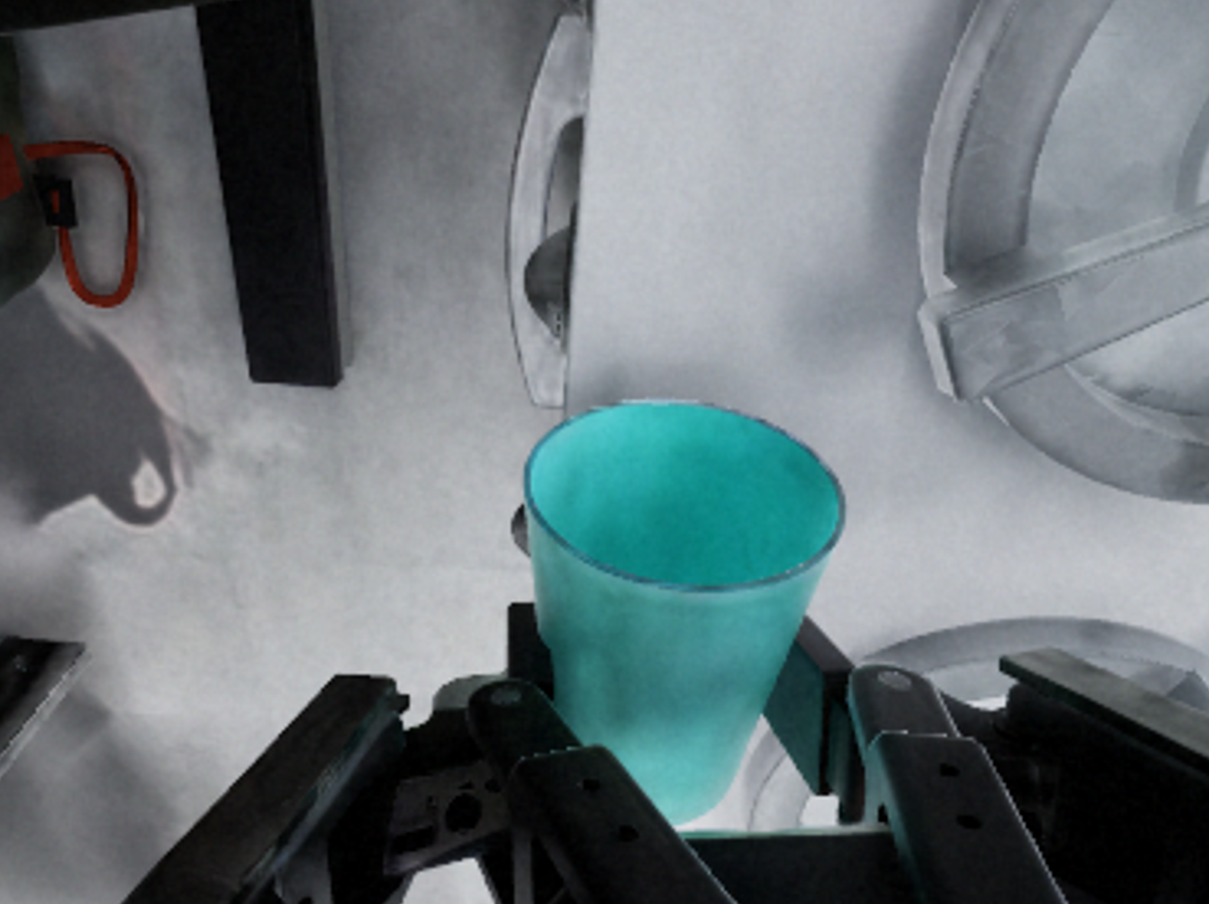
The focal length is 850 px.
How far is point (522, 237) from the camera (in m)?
0.274
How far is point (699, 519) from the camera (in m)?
0.163
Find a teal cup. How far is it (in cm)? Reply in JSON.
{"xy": [692, 532], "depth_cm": 16.5}
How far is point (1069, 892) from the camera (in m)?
0.114
